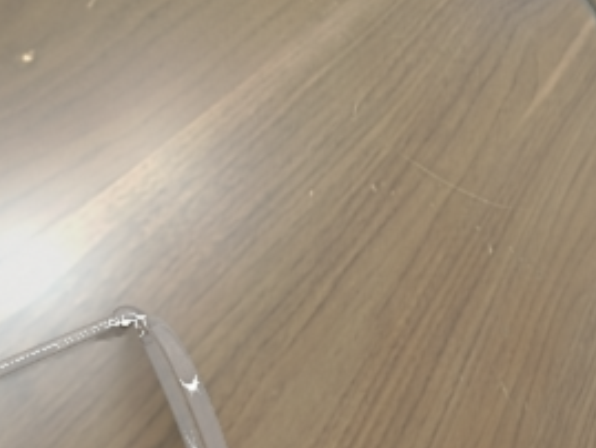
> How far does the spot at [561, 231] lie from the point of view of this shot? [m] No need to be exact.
0.32 meters.
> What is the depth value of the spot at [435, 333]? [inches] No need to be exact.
9 inches.
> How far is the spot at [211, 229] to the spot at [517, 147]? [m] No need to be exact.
0.20 meters.
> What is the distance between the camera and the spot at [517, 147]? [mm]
315 millimeters.
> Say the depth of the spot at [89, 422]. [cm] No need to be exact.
15 centimeters.
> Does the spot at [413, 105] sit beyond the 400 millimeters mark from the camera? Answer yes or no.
No.
